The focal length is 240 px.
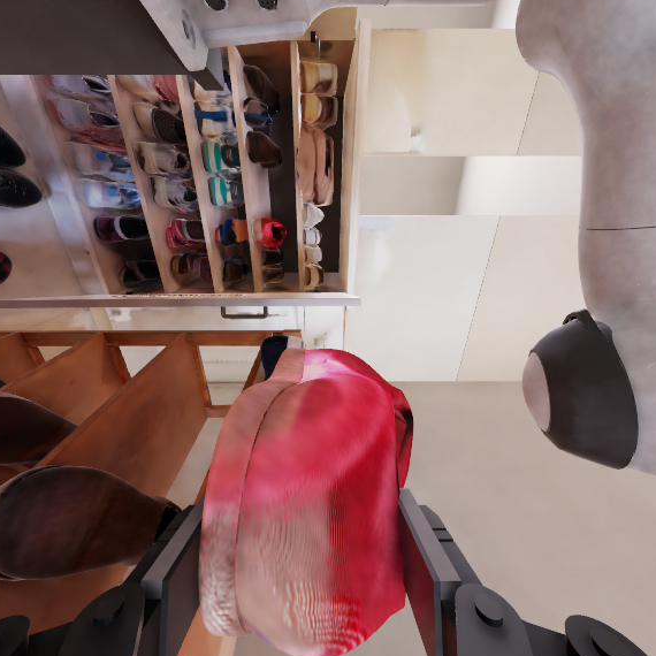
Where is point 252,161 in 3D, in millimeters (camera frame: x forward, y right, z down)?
(736, -251, -548)

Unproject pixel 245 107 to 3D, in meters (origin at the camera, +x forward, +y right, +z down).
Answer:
(0.632, -0.239, -0.634)

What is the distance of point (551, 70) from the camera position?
215 mm

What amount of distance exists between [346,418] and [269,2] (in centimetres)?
22.8

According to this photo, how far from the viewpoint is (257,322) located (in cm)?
90.1

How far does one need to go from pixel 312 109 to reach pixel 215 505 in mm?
934

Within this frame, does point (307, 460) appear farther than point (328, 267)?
No

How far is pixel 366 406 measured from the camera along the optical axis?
10.7 cm

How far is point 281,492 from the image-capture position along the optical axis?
0.08m

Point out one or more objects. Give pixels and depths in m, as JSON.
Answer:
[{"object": "brown slipper", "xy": [60, 533], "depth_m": 0.224}, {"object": "red slipper", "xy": [323, 509], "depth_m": 0.076}]

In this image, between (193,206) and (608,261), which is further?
(193,206)

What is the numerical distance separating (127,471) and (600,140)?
65.2 centimetres

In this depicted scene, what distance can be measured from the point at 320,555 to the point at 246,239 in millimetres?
997

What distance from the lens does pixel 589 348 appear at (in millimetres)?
186

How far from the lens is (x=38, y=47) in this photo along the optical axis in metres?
0.16

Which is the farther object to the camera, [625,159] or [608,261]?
[608,261]

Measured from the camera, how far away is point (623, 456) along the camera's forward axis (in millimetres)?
174

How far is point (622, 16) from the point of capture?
0.526 feet
